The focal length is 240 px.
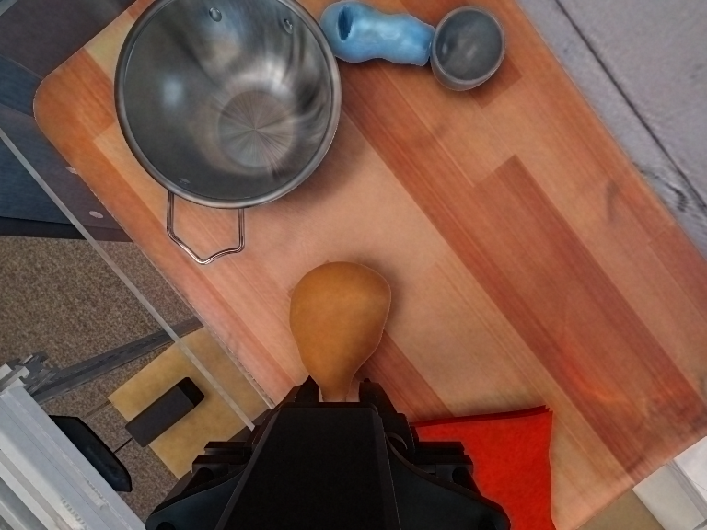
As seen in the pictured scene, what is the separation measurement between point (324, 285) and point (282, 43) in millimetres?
122

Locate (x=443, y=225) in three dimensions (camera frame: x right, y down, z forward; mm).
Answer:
(51, -22, 136)

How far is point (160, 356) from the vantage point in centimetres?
50.5

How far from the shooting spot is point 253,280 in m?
0.137

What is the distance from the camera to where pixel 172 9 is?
104 millimetres

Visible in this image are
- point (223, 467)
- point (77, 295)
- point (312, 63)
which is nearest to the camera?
point (223, 467)

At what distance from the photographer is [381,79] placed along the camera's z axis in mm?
133

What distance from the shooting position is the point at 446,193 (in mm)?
135

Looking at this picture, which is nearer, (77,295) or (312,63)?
(312,63)

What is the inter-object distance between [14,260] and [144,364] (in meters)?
0.458

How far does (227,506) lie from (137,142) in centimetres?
13.6

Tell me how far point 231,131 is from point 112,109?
0.220 ft

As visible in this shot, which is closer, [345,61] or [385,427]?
[385,427]

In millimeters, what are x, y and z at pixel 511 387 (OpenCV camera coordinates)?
(93, 72, 140)

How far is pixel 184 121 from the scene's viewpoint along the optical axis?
127mm

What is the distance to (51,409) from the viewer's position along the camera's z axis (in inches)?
27.05

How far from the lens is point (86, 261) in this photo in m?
0.668
